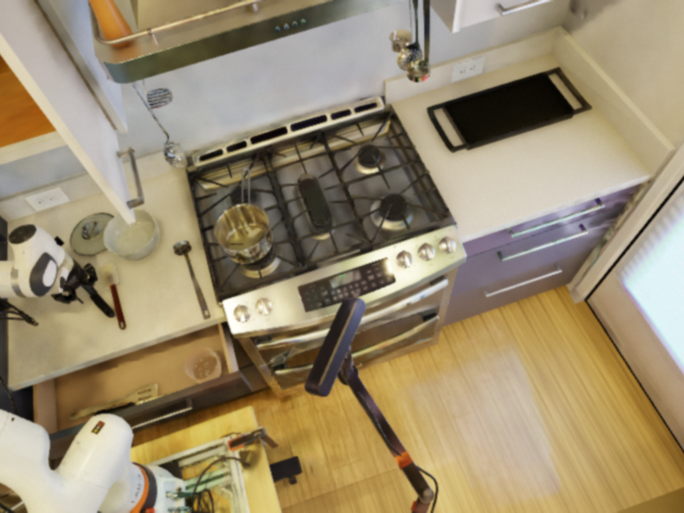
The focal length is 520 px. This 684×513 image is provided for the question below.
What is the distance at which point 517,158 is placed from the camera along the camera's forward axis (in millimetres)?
1806

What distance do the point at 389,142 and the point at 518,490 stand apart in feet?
4.79

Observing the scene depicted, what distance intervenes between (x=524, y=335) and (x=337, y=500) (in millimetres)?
1104

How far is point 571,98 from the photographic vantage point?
1921 mm

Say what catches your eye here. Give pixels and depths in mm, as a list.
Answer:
- cabinet door [94,143]: 1055 mm
- bowl [115,236]: 1737 mm
- oven door [379,340]: 2104 mm
- steel saucepan [260,224]: 1683 mm
- black griddle tray [534,92]: 1917 mm
- drawer [584,230]: 1931 mm

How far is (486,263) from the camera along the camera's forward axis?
196.7 cm

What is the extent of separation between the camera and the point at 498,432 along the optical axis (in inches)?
88.14

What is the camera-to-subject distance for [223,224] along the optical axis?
1627 mm

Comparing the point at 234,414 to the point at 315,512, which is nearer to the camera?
the point at 234,414

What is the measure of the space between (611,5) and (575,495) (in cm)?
177.8

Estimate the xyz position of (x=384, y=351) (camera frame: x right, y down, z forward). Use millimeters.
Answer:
(177, 401, 2234)

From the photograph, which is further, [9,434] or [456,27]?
[456,27]

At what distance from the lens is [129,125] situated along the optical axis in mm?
1681

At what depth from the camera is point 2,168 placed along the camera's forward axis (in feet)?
5.41

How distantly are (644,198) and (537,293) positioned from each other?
29.18 inches

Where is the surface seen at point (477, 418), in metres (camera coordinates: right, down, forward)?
(0.575, 0.691, 2.271)

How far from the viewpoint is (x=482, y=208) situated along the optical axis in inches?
67.56

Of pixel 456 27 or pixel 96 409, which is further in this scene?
pixel 96 409
